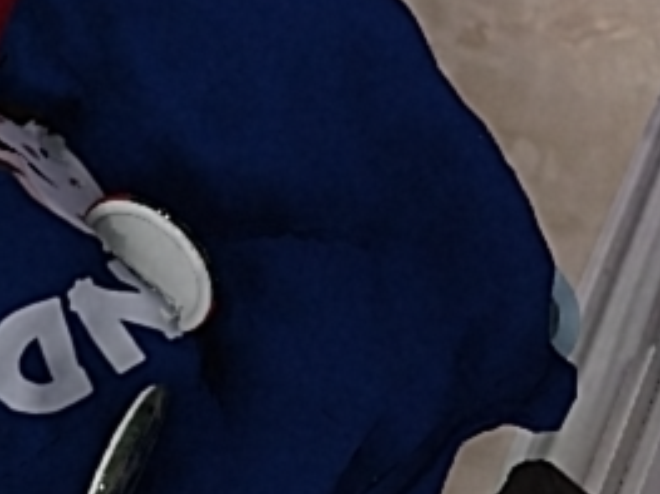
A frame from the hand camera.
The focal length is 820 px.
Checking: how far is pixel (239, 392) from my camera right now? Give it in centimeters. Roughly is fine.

24 cm

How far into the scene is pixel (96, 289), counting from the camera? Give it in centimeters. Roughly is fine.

20 cm

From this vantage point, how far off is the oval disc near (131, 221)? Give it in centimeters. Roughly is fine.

21 cm

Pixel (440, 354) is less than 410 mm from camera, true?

Yep

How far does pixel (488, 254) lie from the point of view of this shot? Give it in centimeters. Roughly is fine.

25 cm

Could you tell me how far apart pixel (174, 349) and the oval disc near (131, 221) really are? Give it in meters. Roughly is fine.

0.04 m

